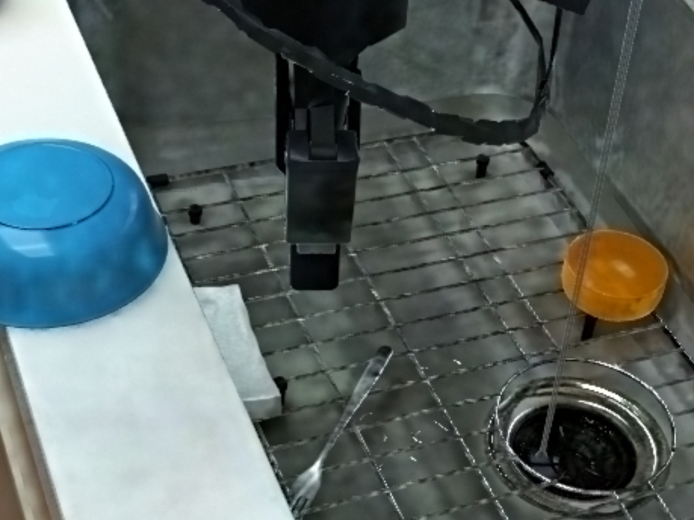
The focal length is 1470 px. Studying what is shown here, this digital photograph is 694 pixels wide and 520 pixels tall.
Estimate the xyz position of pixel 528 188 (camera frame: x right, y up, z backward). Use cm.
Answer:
(14.8, 5.9, -119.5)

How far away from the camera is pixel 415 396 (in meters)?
1.02

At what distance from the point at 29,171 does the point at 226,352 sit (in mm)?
284

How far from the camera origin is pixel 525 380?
3.415ft

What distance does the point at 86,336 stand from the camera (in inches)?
27.10

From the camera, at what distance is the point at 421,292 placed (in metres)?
1.06

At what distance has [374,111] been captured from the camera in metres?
1.20

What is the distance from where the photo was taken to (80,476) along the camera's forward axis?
0.63 m

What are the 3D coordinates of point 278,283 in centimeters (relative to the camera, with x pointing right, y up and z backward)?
(-4.8, -1.7, -105.8)

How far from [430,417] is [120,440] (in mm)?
396

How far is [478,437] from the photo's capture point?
99.7cm

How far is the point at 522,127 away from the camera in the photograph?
22.52 inches

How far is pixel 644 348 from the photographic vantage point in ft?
3.51

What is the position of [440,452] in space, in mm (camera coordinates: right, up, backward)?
(63, -129, -982)

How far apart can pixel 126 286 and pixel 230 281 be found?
376 mm
